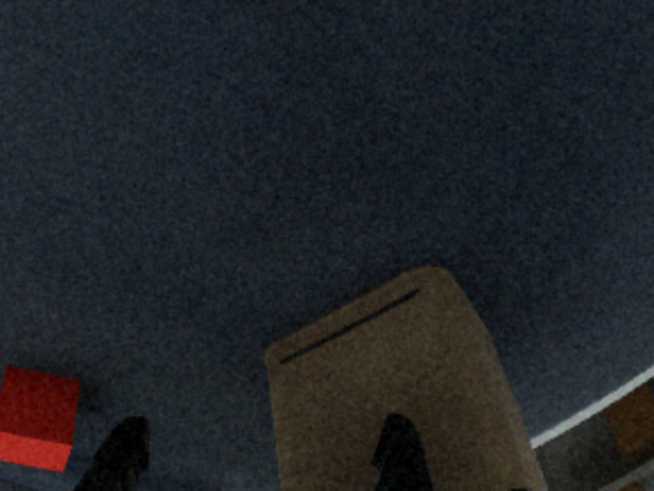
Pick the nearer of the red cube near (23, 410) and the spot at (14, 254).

The spot at (14, 254).

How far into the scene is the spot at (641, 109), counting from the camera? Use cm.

14.4 cm.

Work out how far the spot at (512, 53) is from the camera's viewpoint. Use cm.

12.3 cm.

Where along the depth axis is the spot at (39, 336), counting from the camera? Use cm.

16.0 cm.

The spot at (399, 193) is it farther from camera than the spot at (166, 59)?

Yes.

